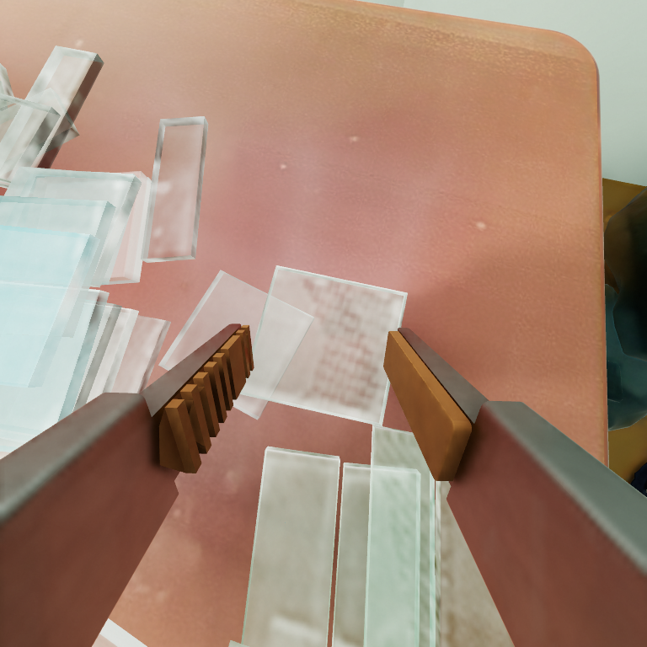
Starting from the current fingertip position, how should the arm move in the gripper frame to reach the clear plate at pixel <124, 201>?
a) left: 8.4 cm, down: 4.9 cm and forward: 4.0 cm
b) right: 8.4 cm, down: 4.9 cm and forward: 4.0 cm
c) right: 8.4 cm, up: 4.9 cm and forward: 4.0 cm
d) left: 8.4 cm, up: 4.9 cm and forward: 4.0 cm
d) left: 8.4 cm, up: 4.9 cm and forward: 4.0 cm
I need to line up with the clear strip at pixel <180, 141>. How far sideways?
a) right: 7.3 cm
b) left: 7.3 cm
b) left: 7.3 cm
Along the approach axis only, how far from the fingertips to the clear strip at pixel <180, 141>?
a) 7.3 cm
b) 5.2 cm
a) 7.3 cm
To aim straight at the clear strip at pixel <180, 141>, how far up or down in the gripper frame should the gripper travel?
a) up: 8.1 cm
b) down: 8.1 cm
a) up: 8.1 cm
